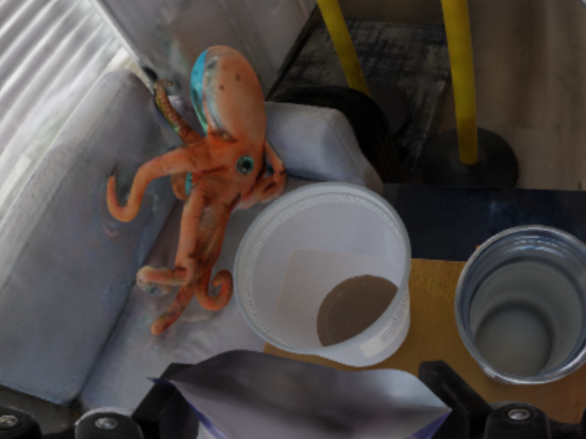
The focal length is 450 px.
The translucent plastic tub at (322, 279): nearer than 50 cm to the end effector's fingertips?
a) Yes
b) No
a
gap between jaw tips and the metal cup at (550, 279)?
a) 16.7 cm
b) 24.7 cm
b
